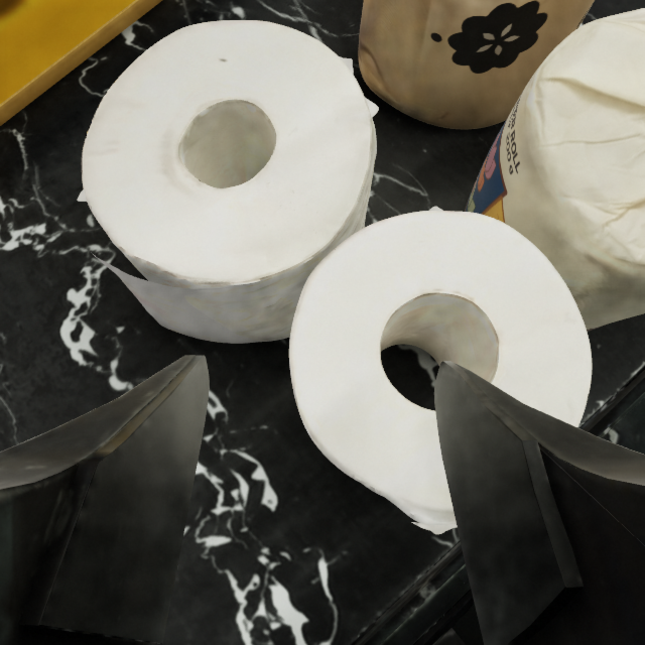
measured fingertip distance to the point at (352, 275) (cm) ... 6.6
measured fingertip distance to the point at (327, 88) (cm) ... 12.4
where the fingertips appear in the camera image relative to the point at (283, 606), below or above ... above
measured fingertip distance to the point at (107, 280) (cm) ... 20.7
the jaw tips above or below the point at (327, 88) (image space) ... below
